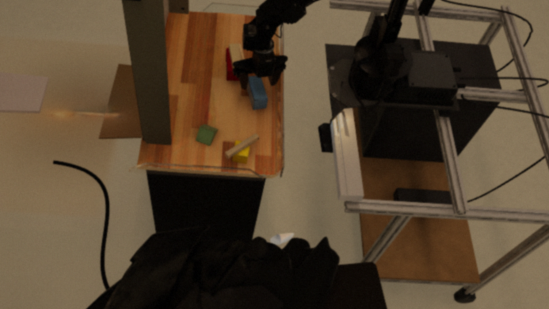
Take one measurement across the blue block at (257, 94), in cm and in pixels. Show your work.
Physical span ~ 6.6 cm
Endpoints: (252, 76), (261, 108)
Span in the image = sqrt((261 - 252)**2 + (108 - 76)**2) = 33 px
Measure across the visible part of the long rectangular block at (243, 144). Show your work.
Physical span ~ 7.1 cm
Endpoints: (225, 156), (258, 135)
Span in the image = sqrt((258 - 225)**2 + (156 - 135)**2) = 39 px
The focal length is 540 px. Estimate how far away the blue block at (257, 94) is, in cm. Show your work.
Distance = focal length * physical span / span in the image = 540 * 6.6 / 33 = 108.0 cm
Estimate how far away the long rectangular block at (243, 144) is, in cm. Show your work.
Distance = focal length * physical span / span in the image = 540 * 7.1 / 39 = 98.3 cm
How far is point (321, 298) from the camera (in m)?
0.884
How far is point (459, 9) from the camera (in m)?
1.285
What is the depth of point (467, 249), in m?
1.324
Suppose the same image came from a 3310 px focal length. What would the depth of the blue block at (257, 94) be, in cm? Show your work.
Distance = focal length * physical span / span in the image = 3310 * 6.6 / 33 = 662.0 cm
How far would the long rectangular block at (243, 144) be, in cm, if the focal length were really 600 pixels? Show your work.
Distance = focal length * physical span / span in the image = 600 * 7.1 / 39 = 109.2 cm
